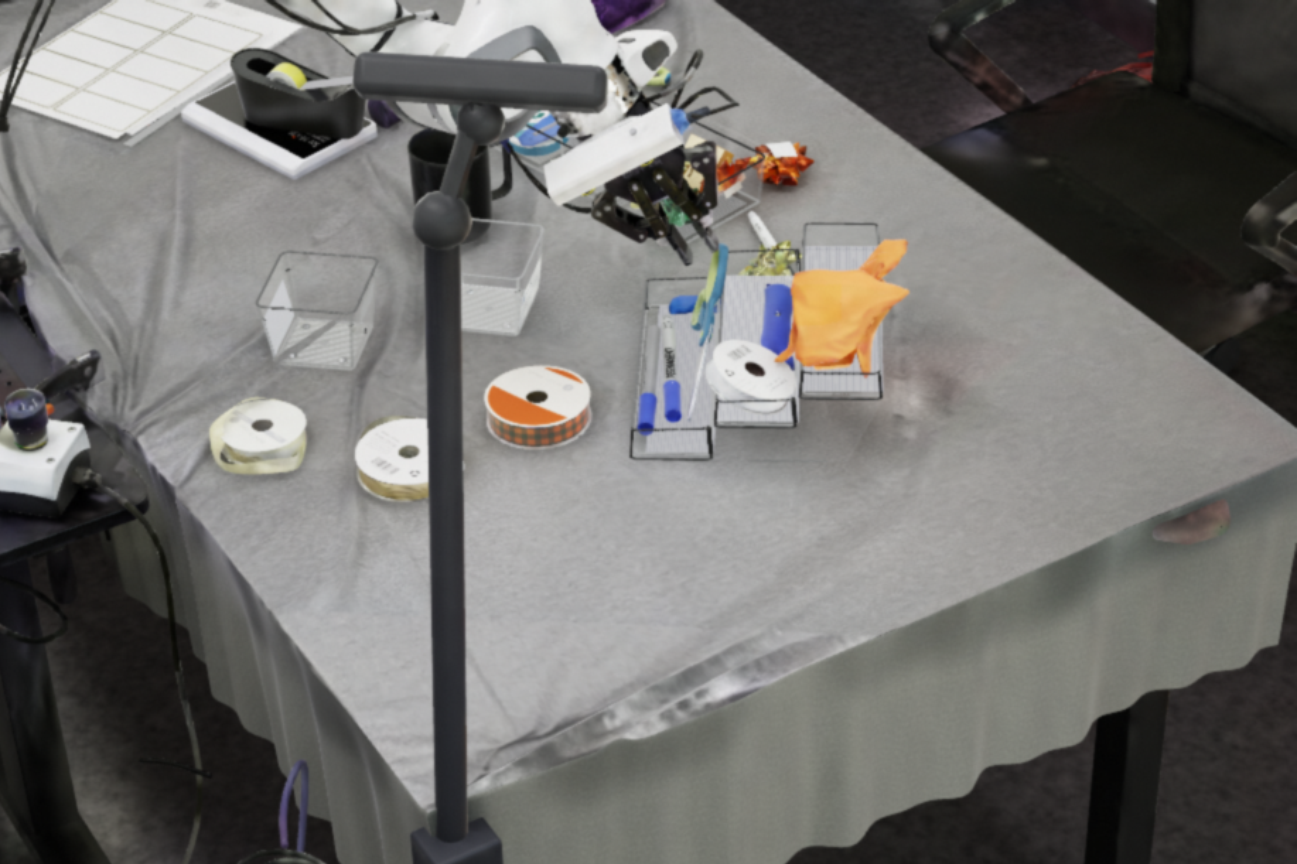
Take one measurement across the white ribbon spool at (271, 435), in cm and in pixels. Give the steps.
Physical span ≈ 9.0 cm
Opposite edges: (209, 435), (306, 435)
Span in the image = 306 − 209 = 97 px
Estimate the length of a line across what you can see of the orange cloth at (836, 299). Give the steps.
Physical span ≈ 9.2 cm
Opposite edges: (790, 289), (888, 311)
Span in the image = √((888 − 790)² + (311 − 289)²) = 100 px
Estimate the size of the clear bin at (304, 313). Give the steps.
Physical span ≈ 11.7 cm
Opposite edges: (310, 367), (319, 253)
Span in the image = √((319 − 310)² + (367 − 253)²) = 114 px
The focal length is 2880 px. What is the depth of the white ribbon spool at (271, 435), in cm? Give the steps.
Distance = focal length × physical span ÷ span in the image = 2880 × 9.0 ÷ 97 = 267.2 cm
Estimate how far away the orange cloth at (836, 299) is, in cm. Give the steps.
Distance = focal length × physical span ÷ span in the image = 2880 × 9.2 ÷ 100 = 265.0 cm
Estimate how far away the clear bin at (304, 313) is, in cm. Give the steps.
Distance = focal length × physical span ÷ span in the image = 2880 × 11.7 ÷ 114 = 295.6 cm
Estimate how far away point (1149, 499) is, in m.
2.573
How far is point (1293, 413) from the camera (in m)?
3.873
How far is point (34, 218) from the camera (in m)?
3.037
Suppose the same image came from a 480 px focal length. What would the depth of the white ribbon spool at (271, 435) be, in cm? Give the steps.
Distance = focal length × physical span ÷ span in the image = 480 × 9.0 ÷ 97 = 44.5 cm
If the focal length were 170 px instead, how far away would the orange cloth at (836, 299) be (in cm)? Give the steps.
Distance = focal length × physical span ÷ span in the image = 170 × 9.2 ÷ 100 = 15.6 cm
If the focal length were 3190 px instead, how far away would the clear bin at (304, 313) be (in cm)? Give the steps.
Distance = focal length × physical span ÷ span in the image = 3190 × 11.7 ÷ 114 = 327.4 cm
